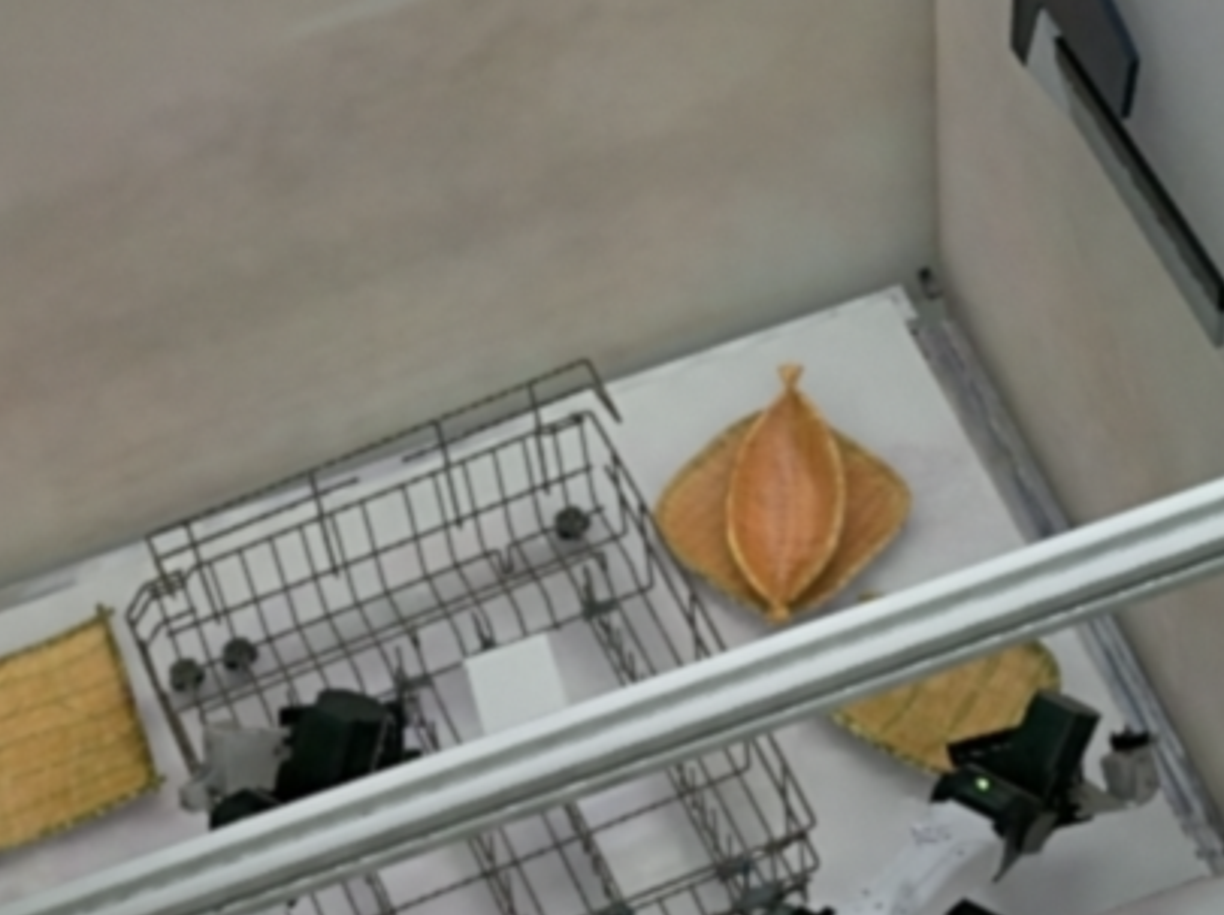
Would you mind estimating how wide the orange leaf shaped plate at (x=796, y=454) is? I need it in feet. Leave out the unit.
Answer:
0.4
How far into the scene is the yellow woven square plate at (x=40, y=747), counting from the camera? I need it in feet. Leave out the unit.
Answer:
11.3
